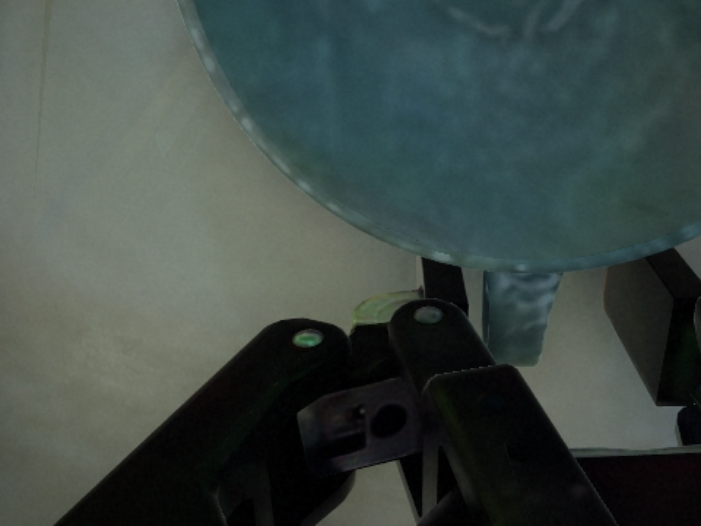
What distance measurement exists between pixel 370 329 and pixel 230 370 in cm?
2.8

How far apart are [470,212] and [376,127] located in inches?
0.91

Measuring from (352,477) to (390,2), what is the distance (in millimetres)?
85

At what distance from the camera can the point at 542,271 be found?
0.409ft

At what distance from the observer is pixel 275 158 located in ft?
0.40

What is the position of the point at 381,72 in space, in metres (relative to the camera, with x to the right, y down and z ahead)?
(0.006, -0.035, 0.149)

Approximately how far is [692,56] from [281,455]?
0.318 feet

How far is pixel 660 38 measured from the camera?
0.14 m

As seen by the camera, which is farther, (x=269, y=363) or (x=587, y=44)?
(x=587, y=44)

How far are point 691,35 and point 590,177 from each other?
0.03m

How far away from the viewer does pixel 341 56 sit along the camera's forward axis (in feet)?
0.48

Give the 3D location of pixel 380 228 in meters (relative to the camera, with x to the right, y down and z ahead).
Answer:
(0.005, -0.005, 0.125)

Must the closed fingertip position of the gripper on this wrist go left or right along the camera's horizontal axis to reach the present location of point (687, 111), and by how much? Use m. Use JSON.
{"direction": "right", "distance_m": 0.020}

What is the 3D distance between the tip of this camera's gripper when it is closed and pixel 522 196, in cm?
3.2

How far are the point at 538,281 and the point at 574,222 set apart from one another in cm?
1.2

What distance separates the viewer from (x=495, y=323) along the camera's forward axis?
13.5 cm

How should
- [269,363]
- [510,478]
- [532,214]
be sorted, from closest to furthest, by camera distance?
[510,478] → [269,363] → [532,214]

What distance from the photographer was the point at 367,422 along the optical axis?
120 millimetres

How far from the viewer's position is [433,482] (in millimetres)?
104

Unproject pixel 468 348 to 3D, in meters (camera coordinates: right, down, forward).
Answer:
(0.017, 0.012, 0.115)

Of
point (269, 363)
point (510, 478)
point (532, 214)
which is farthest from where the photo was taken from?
point (532, 214)

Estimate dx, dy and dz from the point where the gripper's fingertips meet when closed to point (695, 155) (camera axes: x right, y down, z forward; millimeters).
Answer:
(19, -17, -38)

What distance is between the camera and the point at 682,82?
14.0cm

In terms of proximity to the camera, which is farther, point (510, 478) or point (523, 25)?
point (523, 25)

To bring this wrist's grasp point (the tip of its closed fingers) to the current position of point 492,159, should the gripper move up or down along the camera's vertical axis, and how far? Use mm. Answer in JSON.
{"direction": "up", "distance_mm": 18}

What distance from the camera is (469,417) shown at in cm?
9.3

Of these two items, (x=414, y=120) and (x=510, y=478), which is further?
(x=414, y=120)
